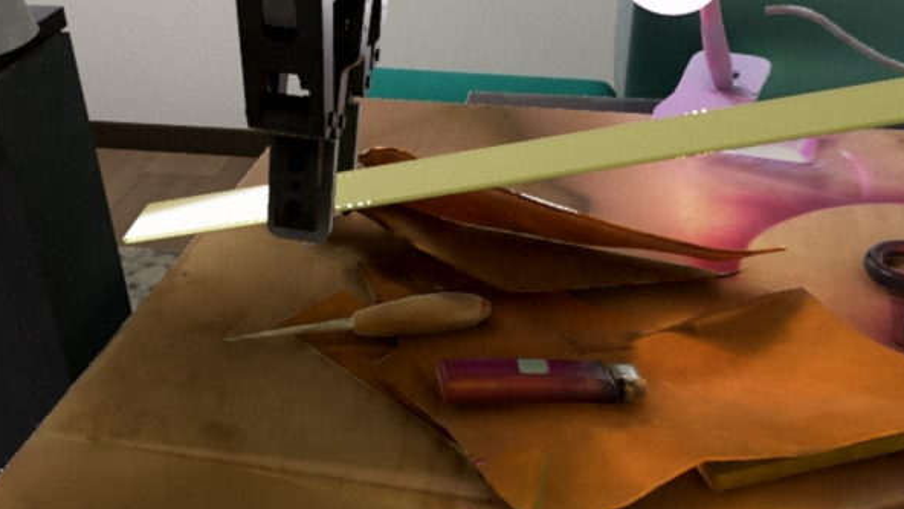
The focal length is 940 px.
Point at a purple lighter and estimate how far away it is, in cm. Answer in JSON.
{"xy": [564, 381], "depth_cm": 36.4}
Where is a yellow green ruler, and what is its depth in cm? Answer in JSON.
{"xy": [547, 161], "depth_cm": 31.6}
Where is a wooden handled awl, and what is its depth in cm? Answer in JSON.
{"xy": [416, 323], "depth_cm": 42.2}
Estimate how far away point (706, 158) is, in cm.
57.2
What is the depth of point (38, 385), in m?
0.970
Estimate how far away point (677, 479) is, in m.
0.352
